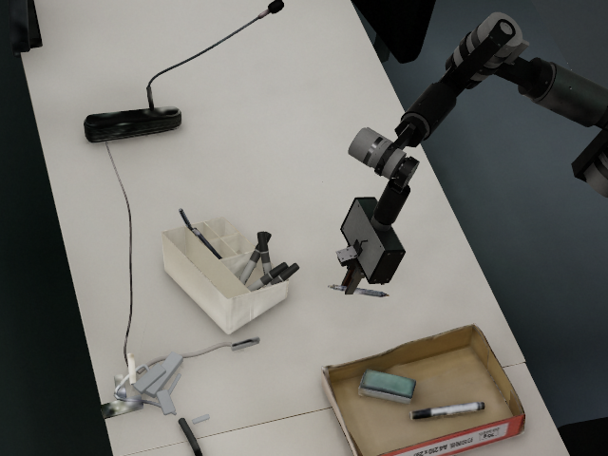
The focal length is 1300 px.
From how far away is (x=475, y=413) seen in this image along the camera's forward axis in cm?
253.7

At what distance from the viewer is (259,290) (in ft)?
8.565

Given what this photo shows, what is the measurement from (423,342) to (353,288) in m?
0.224

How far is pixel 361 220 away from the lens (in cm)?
236.6

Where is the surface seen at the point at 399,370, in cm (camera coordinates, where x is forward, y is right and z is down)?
(259.6, 19.0, 28.5)

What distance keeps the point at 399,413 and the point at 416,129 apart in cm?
57.6

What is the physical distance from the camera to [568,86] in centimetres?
247.6

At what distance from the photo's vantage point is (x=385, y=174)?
2262 millimetres

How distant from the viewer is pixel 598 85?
2.518m

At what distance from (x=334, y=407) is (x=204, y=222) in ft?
1.653

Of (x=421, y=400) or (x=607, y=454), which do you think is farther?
(x=607, y=454)

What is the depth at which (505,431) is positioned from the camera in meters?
2.483

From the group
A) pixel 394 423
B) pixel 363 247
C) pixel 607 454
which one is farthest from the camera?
pixel 607 454

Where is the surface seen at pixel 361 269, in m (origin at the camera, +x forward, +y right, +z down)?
(2.371, 0.105, 0.075)

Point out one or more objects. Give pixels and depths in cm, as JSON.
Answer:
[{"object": "thick black marker", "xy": [262, 243], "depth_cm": 267.6}, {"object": "whiteboard marker", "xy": [460, 408], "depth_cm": 252.3}, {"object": "green board eraser", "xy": [369, 382], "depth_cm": 253.6}]

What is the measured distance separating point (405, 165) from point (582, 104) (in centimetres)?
45.6

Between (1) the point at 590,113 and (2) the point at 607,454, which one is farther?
(2) the point at 607,454

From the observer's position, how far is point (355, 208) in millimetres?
2383
